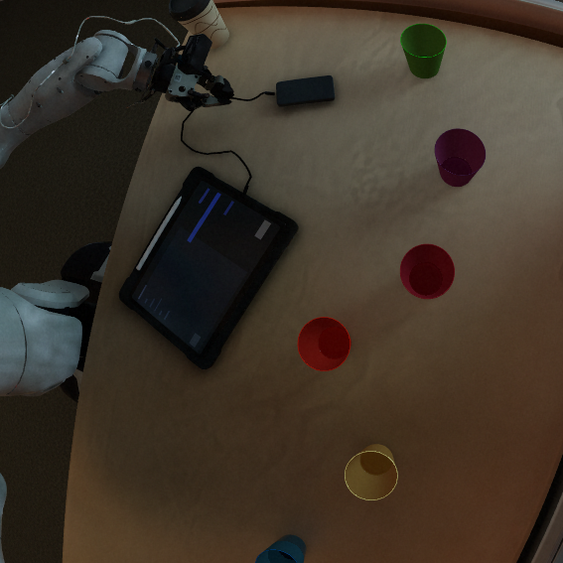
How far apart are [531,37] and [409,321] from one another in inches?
25.46

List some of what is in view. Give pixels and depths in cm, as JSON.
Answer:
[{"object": "purple plastic cup", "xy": [450, 166], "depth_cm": 65.8}, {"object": "yellow plastic cup", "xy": [373, 465], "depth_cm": 63.9}, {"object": "green plastic cup", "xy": [426, 46], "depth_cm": 66.7}, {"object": "pink plastic cup", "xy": [428, 272], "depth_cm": 65.1}, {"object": "black tablet", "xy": [191, 280], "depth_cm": 76.6}, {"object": "dark power bank", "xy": [303, 90], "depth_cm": 74.1}]

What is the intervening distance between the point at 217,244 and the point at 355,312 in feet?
0.898

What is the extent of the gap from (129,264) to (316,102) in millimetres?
488

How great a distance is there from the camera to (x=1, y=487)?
0.685 metres

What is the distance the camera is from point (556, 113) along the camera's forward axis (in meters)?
0.607

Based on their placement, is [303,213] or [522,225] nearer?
[522,225]

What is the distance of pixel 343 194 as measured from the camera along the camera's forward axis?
0.712 metres

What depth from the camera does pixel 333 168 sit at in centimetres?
72.3

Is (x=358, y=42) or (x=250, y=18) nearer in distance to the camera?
(x=358, y=42)

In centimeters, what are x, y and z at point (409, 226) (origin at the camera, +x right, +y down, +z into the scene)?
(21.0, -9.1, 67.0)

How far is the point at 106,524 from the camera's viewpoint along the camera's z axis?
31.11 inches

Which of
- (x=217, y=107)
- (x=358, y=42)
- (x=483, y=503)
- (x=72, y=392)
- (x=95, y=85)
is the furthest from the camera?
(x=72, y=392)

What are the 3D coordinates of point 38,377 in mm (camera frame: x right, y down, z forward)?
(-492, 188, 743)

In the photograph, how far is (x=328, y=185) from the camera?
722 millimetres

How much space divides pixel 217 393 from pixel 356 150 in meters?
0.499

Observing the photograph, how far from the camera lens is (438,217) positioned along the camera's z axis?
657 millimetres

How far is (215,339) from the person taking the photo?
73.6cm
